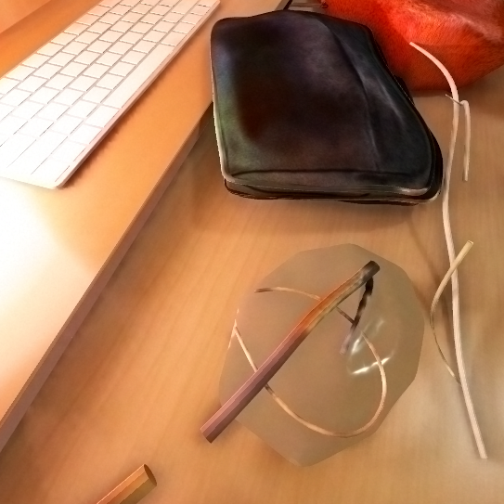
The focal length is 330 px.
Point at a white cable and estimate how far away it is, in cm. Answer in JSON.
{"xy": [444, 282], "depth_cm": 18.9}
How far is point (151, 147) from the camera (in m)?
0.239
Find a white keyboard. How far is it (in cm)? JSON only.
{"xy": [10, 137], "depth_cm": 23.4}
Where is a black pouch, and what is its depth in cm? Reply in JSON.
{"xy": [298, 76], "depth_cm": 23.6}
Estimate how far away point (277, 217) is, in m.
0.233
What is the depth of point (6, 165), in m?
0.219
